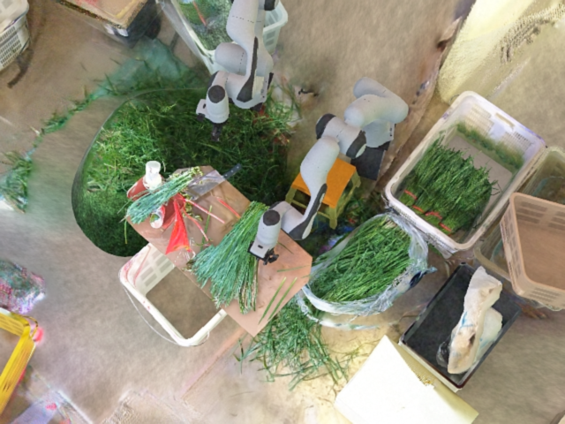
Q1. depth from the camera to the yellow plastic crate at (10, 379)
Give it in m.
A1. Approximately 4.2m

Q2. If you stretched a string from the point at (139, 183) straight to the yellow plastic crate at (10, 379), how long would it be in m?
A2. Approximately 1.0m

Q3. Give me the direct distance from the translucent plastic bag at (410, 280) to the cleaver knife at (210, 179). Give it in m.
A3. Approximately 1.0m

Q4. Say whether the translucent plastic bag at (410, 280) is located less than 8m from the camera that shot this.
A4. Yes

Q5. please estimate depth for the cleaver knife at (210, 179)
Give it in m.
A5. Approximately 4.3m

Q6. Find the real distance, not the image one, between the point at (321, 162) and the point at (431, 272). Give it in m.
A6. Approximately 0.9m

